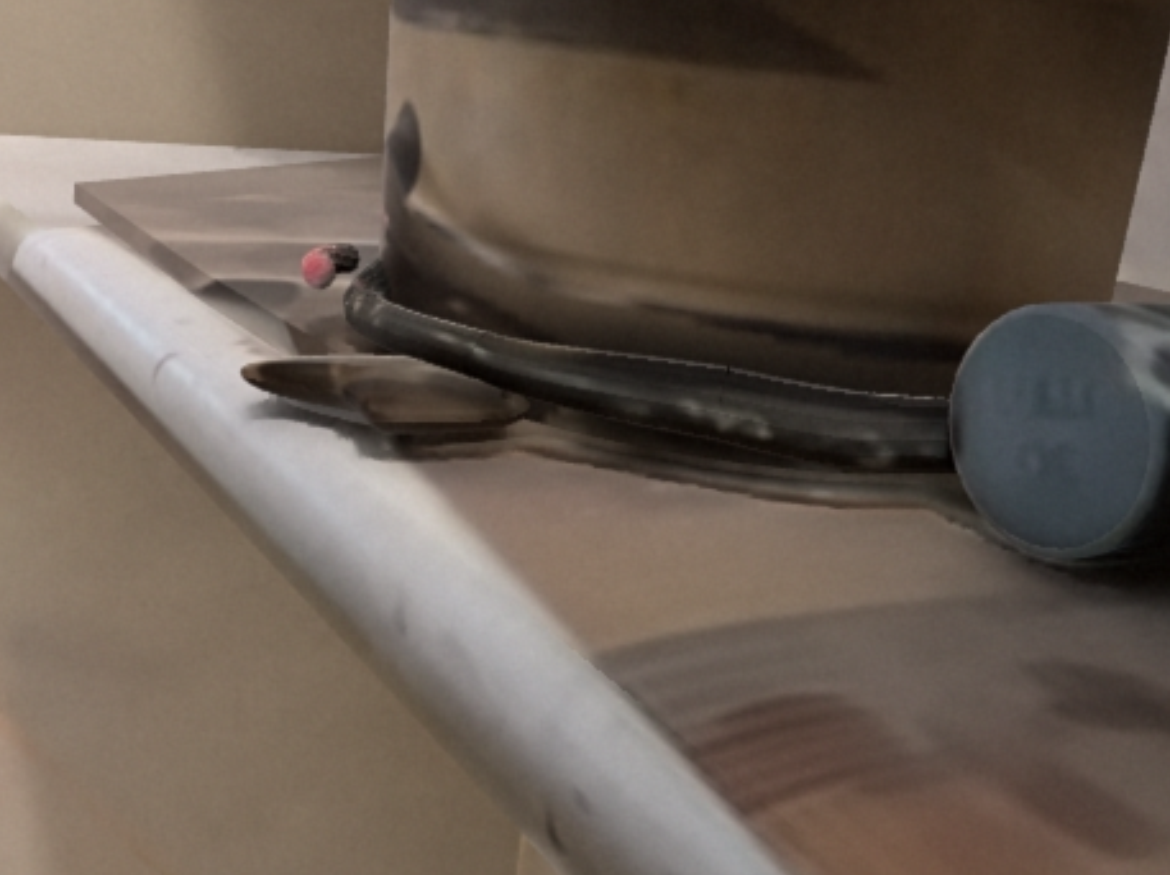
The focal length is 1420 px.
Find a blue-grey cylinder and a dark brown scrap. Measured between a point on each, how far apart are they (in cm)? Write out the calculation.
Blue-grey cylinder: at (1140, 395), depth ≈ 18.3 cm
Dark brown scrap: at (354, 382), depth ≈ 22.0 cm
Difference across the image ≈ 10.4 cm
Depth difference = 22.0 - 18.3 = 3.7 cm
Straight-line distance = sqrt(difference across the image^2 + depth difference^2) = sqrt(10.4^2 + 3.7^2) = 11.0 cm
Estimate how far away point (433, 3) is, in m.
0.250
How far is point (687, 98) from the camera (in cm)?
21.9
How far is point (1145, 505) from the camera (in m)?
0.184
